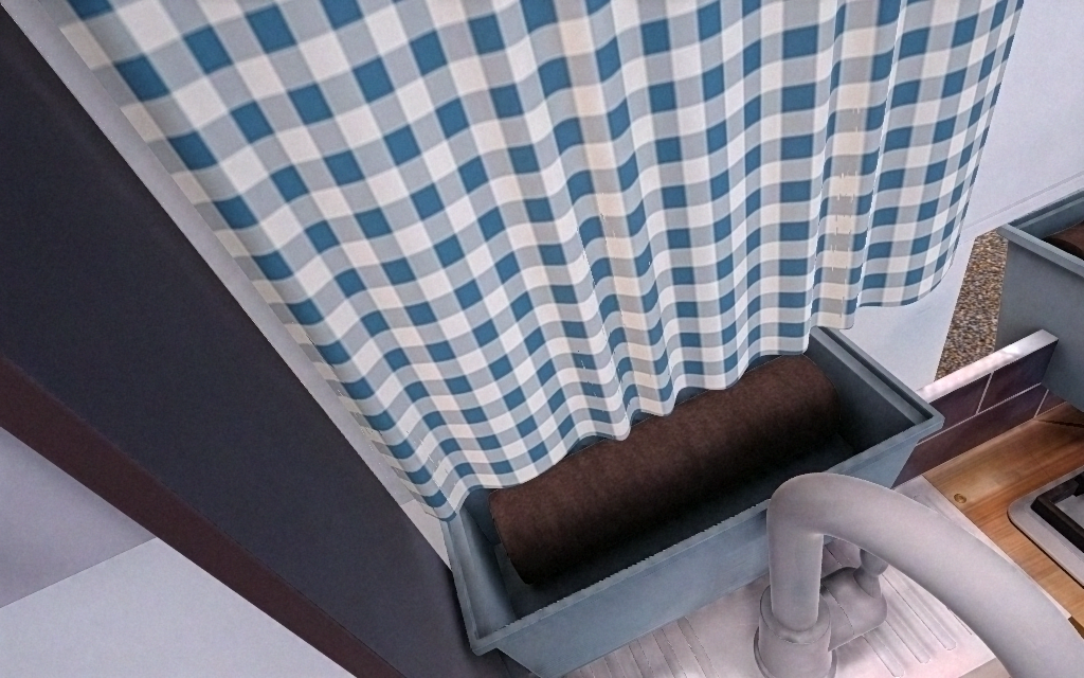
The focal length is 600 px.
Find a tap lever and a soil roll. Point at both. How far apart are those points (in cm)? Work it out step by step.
Tap lever: at (870, 601), depth: about 34.2 cm
Soil roll: at (617, 498), depth: about 32.9 cm
Offset in the image plane: about 16.0 cm
Depth offset = 34.2 - 32.9 = 1.3 cm
Straight-line distance = sqrt(offset in the image plane^2 + depth offset^2) = sqrt(16.0^2 + 1.3^2) = 16.1 cm
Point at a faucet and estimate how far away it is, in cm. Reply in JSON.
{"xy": [994, 589], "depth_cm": 18.0}
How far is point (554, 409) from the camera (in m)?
0.253
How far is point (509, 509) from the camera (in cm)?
33.4
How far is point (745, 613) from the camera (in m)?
0.408
